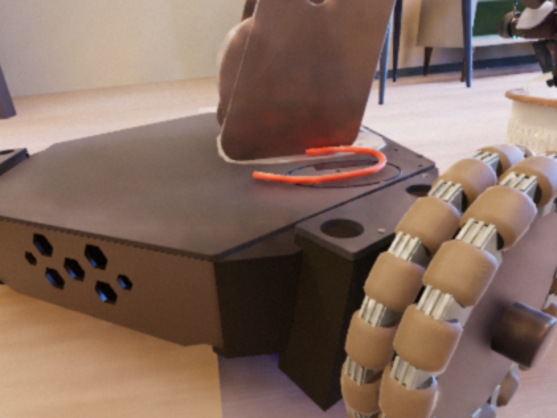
When the spot at (308, 416) and the spot at (158, 156) are compared by camera distance, the farther is the spot at (158, 156).
The Euclidean distance from the spot at (377, 347) to the spot at (343, 81) measures 271 mm.
The camera sees the spot at (377, 347) at a depth of 179 mm.
Taking depth into account, the spot at (465, 119) and the spot at (158, 156) are 989 mm apart.
Comparing the spot at (278, 151) and the spot at (7, 238), the more distant object is the spot at (278, 151).
